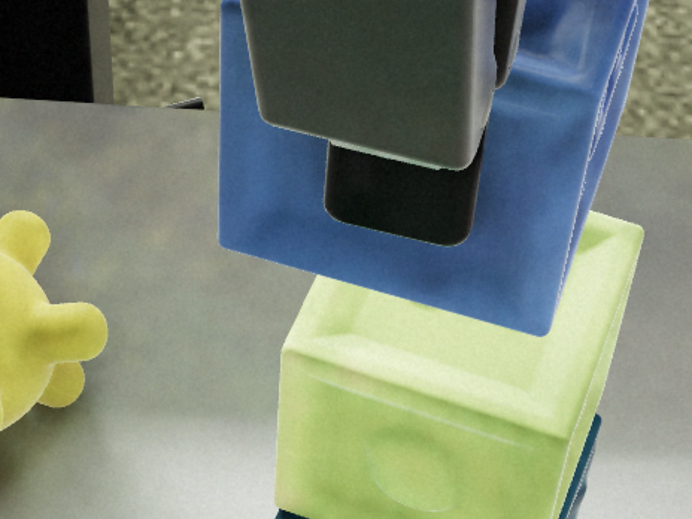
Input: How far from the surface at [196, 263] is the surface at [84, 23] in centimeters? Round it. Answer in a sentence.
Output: That's roughly 22 centimetres.
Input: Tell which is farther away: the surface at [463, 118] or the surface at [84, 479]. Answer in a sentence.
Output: The surface at [84, 479] is more distant.
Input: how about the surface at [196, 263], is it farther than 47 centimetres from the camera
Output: Yes
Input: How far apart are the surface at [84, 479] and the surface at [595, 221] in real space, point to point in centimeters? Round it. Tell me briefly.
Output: approx 20 centimetres
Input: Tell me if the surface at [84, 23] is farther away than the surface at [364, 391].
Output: Yes
